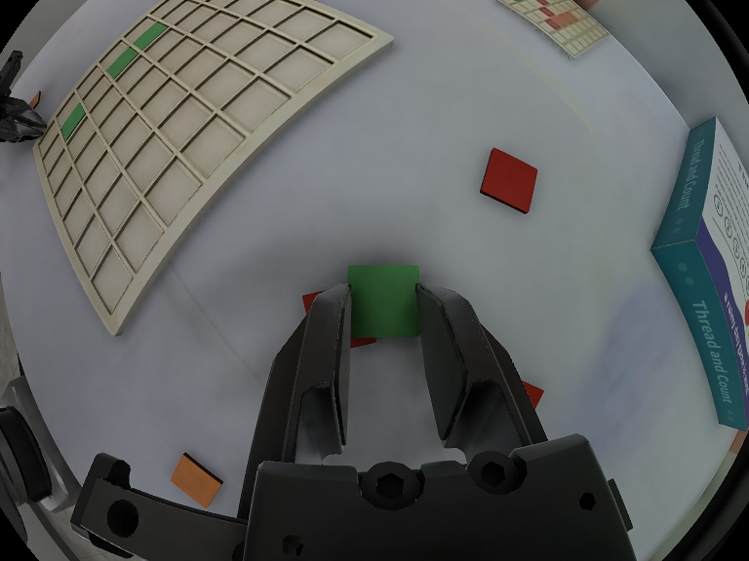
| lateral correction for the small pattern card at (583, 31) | Right. |
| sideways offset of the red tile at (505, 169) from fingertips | Right: 58 millimeters. |
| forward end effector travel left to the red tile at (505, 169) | 42 millimeters. |
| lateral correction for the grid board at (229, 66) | Left. |
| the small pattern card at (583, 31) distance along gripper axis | 124 millimeters. |
